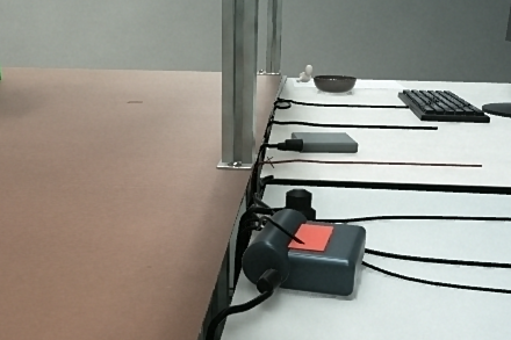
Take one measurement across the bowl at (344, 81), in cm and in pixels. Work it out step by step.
True span ≈ 10.1 cm
Edges: (314, 84), (355, 84)
Span in the image = 355 - 314 = 41 px
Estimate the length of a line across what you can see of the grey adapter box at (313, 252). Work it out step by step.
True span ≈ 8.7 cm
Edges: (249, 243), (362, 259)
Span in the image = √((362 - 249)² + (259 - 243)²) = 114 px
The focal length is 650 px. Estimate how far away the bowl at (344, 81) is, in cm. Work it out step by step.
Distance from the camera = focal length × true span / span in the image = 650 × 10.1 / 41 = 160.1 cm
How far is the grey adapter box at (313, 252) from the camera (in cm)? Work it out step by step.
Distance from the camera = focal length × true span / span in the image = 650 × 8.7 / 114 = 49.6 cm
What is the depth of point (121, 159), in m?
0.852
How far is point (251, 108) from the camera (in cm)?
80.1
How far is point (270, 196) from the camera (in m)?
0.743
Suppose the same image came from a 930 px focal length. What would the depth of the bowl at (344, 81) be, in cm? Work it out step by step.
Distance from the camera = focal length × true span / span in the image = 930 × 10.1 / 41 = 229.1 cm
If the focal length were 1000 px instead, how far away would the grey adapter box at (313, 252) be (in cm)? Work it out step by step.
Distance from the camera = focal length × true span / span in the image = 1000 × 8.7 / 114 = 76.3 cm
